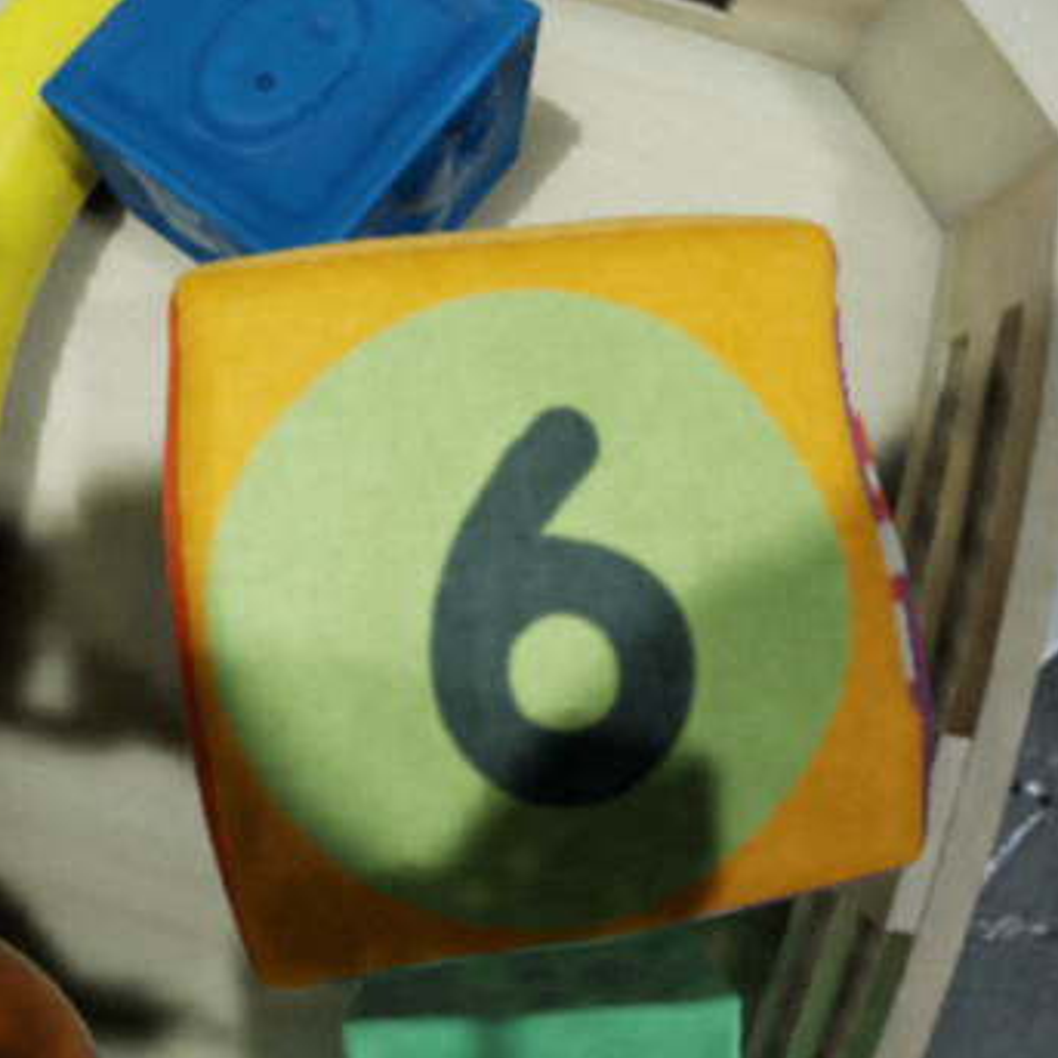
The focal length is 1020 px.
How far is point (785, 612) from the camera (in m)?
0.104
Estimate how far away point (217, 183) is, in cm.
13.5
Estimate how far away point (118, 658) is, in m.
0.177
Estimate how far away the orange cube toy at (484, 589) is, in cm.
11.0
